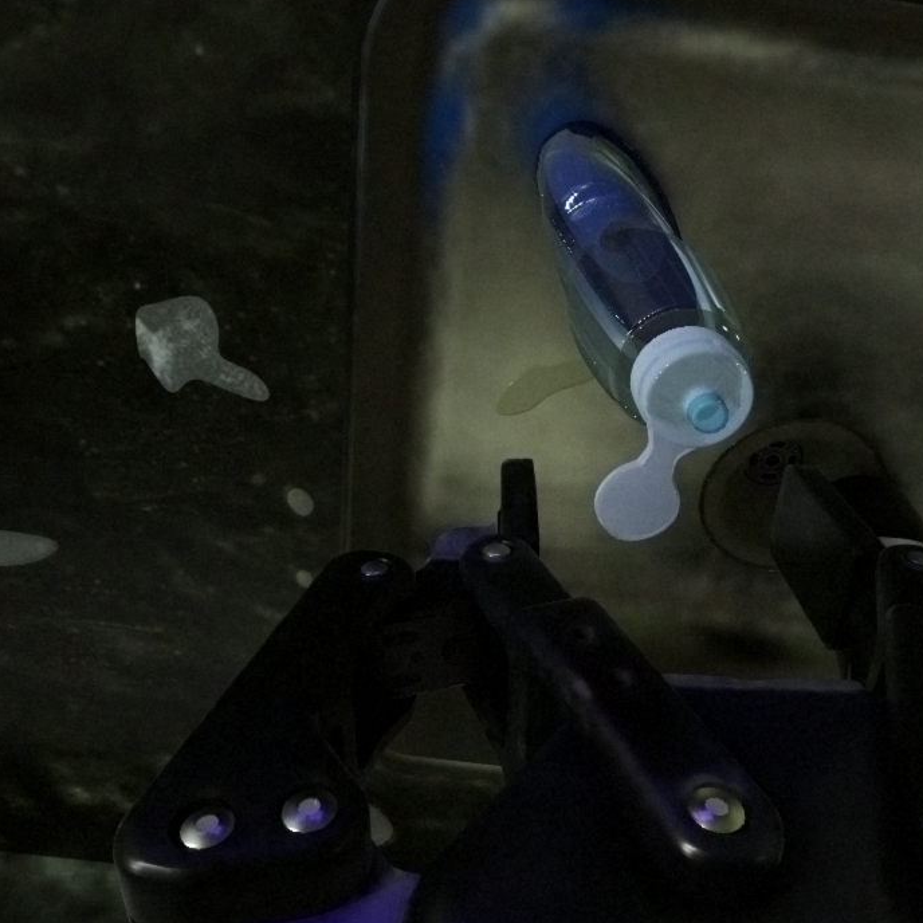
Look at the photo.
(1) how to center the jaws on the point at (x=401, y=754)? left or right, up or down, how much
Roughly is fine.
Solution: You'd go 9 cm to the left and 25 cm down.
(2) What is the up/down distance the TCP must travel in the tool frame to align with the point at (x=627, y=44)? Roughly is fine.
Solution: Just 11 cm up.
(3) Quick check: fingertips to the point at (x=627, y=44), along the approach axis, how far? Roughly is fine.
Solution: Around 25 cm forward.
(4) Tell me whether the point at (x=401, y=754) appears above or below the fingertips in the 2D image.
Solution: The point at (x=401, y=754) appears below the fingertips in the 2D image.
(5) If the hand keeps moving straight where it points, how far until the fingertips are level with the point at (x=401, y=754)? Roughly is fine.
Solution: Roughly 17 cm ahead of the tips.
